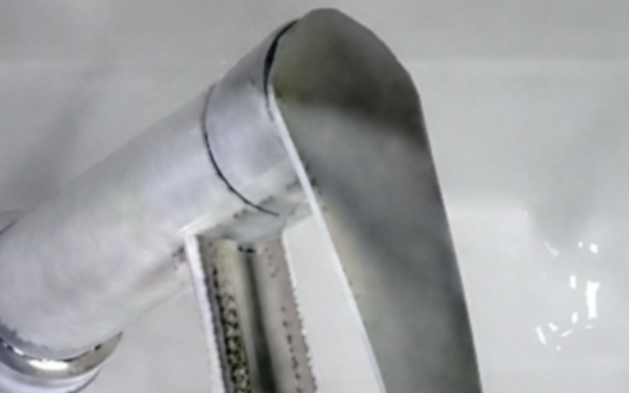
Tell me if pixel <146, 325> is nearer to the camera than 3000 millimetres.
yes

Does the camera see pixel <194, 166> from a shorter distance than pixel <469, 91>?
yes

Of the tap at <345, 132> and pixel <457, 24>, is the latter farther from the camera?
yes

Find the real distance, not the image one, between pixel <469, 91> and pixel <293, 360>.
163 millimetres

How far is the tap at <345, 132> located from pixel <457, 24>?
187 millimetres

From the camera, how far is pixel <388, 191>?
899 millimetres

